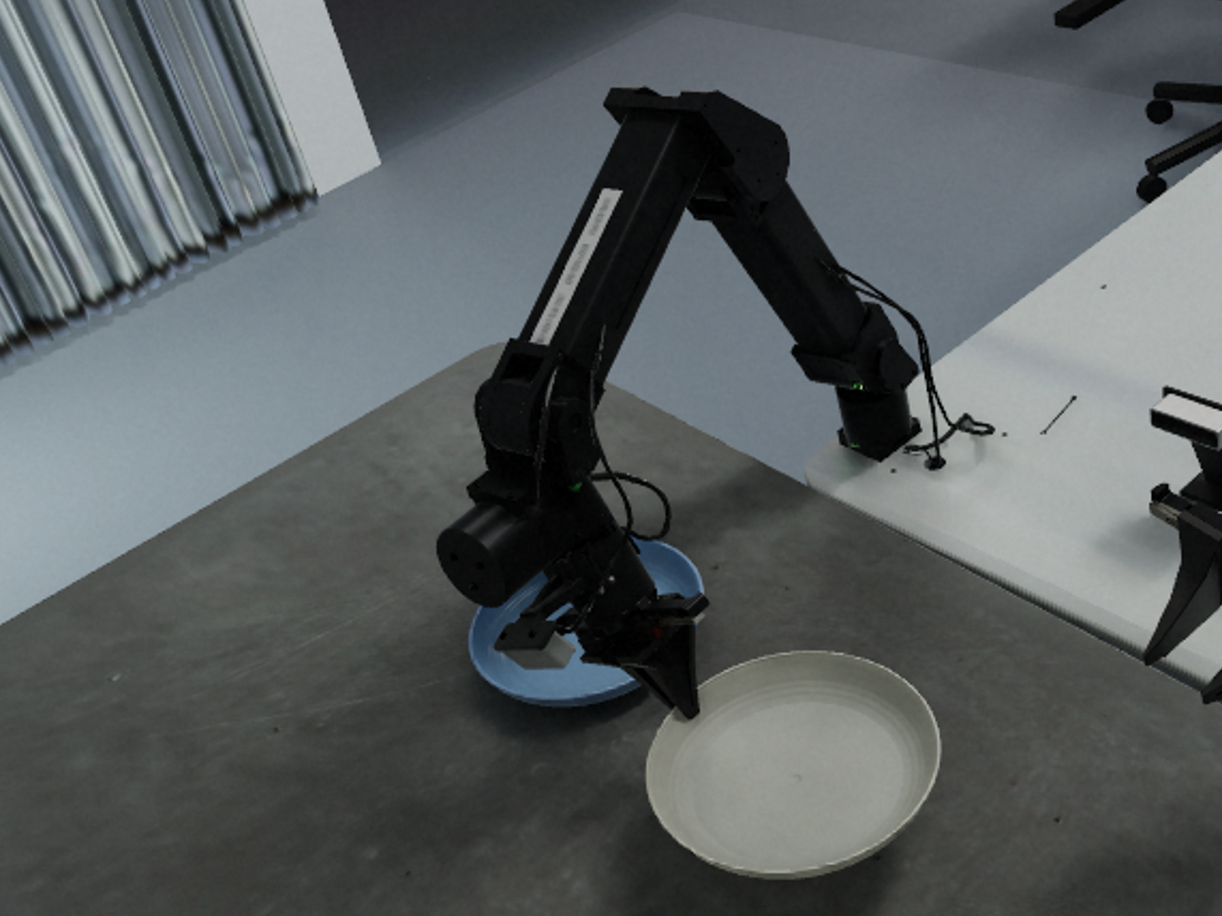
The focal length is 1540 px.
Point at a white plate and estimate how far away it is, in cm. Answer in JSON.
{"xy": [795, 743], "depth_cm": 106.2}
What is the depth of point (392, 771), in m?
1.192
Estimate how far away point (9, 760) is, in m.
1.310
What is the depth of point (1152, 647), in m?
0.839
